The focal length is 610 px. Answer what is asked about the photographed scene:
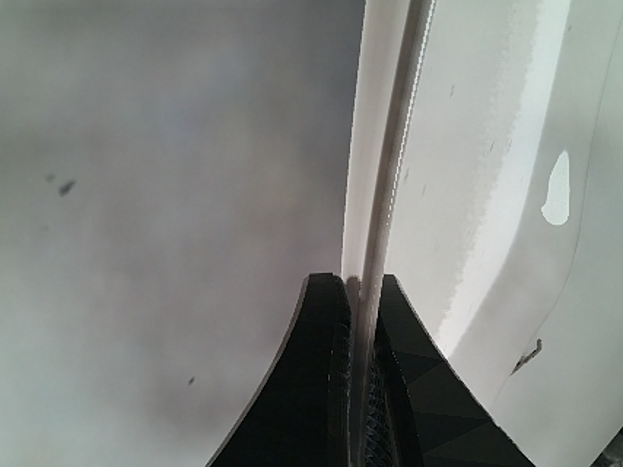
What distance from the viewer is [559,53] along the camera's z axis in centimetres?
24.2

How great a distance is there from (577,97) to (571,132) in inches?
0.62

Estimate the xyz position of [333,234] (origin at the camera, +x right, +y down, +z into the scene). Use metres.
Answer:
(0.007, 0.000, 0.202)

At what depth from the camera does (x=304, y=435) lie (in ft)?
0.223

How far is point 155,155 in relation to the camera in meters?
0.147

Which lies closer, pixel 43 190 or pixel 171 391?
pixel 43 190

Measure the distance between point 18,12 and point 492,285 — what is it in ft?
0.667

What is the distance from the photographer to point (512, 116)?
7.94 inches

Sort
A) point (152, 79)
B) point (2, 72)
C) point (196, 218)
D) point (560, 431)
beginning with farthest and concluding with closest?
point (560, 431)
point (196, 218)
point (152, 79)
point (2, 72)

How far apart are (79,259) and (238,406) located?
0.084 metres

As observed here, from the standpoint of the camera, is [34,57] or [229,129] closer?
[34,57]

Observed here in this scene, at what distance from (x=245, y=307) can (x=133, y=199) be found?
0.182ft

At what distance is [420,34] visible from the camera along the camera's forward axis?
0.063 m

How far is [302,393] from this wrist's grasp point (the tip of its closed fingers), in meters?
0.036

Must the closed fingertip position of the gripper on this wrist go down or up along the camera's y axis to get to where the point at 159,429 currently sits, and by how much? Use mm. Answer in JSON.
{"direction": "down", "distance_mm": 42}

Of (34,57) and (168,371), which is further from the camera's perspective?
(168,371)

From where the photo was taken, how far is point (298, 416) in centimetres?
7.1

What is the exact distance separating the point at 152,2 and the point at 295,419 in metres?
0.099

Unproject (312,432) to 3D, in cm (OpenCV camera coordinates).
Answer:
(0.0, 2.2, 6.8)

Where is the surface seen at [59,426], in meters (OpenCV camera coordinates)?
(-0.065, 0.050, 0.160)

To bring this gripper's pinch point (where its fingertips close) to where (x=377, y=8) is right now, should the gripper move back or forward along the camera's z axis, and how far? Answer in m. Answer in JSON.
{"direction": "back", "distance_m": 0.028}

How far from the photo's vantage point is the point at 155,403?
0.588ft

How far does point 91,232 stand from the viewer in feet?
0.473

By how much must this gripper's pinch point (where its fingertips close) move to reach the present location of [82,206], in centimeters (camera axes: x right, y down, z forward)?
(-5.9, -2.3, 3.0)

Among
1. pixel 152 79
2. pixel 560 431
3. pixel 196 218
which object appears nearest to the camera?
pixel 152 79

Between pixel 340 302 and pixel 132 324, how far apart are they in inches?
3.41

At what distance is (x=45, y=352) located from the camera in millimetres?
149
